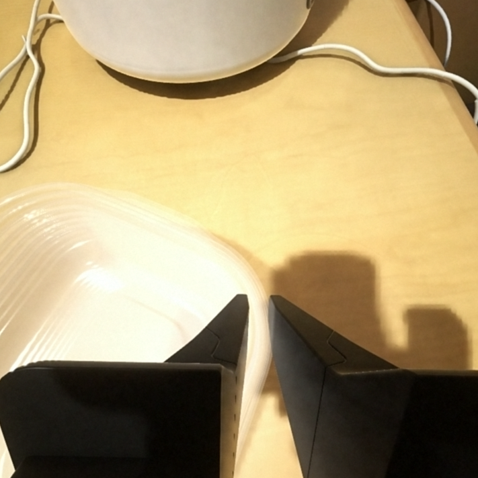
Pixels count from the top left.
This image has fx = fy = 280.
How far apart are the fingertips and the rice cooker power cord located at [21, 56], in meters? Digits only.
0.391
